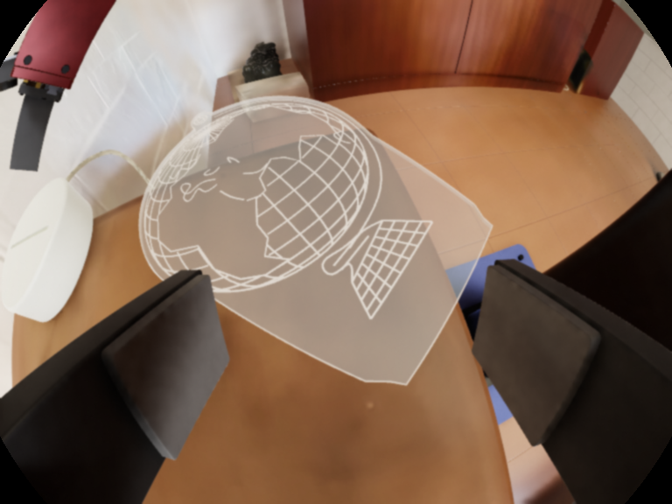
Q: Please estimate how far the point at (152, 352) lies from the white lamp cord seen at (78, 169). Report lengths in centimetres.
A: 24.6 cm.
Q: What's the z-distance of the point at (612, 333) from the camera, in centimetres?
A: 2.2 cm.
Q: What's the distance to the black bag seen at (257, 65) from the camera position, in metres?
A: 0.880 m.
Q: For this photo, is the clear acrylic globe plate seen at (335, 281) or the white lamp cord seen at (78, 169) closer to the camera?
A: The clear acrylic globe plate.
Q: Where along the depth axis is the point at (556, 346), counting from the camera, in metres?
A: 0.032 m.
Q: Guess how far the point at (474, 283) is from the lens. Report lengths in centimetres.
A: 60.3 cm.
